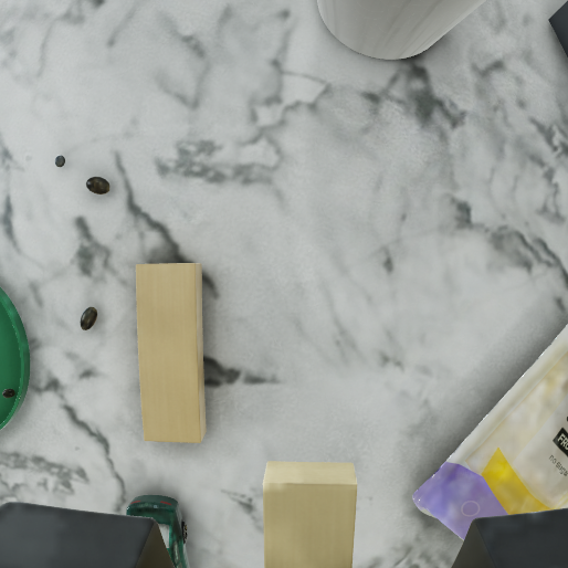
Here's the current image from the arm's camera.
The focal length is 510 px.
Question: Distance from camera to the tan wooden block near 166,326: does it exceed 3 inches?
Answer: Yes.

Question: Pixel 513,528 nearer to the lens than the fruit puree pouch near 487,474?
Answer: Yes.

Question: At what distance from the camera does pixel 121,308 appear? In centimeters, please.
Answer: 21.8 centimeters.

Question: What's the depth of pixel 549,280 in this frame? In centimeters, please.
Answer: 21.5 centimeters.

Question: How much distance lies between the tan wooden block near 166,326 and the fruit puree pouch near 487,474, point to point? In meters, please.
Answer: 0.147 meters.

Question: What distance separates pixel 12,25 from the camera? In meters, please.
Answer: 0.213 meters.

